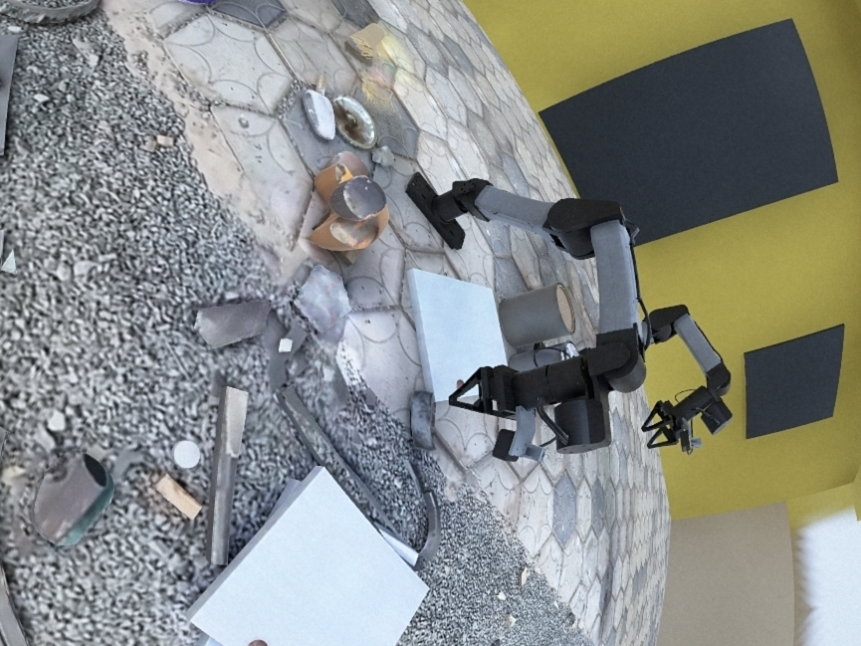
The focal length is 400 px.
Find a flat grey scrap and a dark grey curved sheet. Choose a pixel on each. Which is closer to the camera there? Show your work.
Flat grey scrap: pixel (227, 325), depth ≈ 44.4 cm
Dark grey curved sheet: pixel (421, 402), depth ≈ 68.1 cm
Depths: 44.4 < 68.1
Closer: flat grey scrap
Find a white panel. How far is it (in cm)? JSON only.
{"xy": [310, 590], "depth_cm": 39.6}
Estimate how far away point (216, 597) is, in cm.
31.0
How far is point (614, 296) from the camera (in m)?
0.479
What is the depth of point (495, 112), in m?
1.653
